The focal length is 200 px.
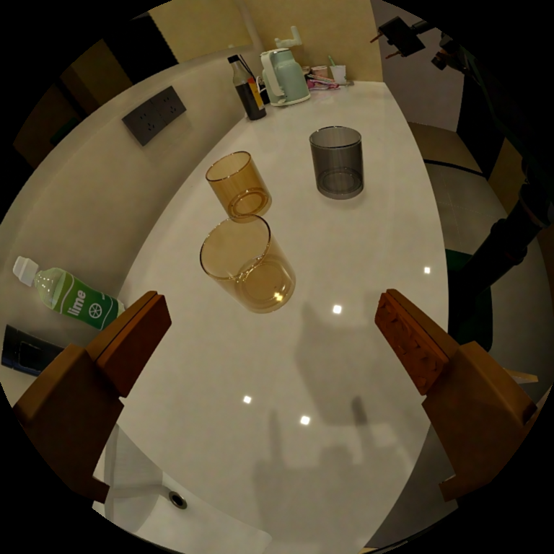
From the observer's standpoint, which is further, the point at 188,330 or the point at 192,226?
the point at 192,226

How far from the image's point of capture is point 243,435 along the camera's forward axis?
0.175m

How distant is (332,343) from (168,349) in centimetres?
22.1

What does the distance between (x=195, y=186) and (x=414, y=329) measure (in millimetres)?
500

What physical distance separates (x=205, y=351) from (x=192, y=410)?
8.2 centimetres

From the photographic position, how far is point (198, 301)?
27.1 cm

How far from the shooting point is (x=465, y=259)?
0.706m

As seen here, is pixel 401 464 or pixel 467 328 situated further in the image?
pixel 467 328

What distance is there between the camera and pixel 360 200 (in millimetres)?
268

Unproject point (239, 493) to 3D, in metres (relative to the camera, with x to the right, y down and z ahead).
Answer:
(-0.044, 0.251, 0.138)

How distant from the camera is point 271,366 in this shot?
20.5 centimetres

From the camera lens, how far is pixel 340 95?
51.5cm

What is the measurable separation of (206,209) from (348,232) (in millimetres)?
264

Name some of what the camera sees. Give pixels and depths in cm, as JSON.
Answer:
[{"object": "green drink bottle", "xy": [71, 303], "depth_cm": 20.2}, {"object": "wall socket", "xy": [148, 121], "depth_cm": 29.3}, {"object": "drinking glass", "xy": [244, 277], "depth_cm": 15.9}, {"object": "mint green kettle", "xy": [278, 86], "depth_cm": 45.3}, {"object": "grey glass", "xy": [342, 182], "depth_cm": 24.5}, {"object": "dark sauce bottle", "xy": [254, 106], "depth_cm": 49.2}]

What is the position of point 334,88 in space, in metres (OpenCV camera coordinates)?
(0.233, -0.767, 0.554)

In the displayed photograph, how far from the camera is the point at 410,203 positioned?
24.2cm

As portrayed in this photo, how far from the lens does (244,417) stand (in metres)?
0.185

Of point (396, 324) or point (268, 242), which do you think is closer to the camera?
point (396, 324)
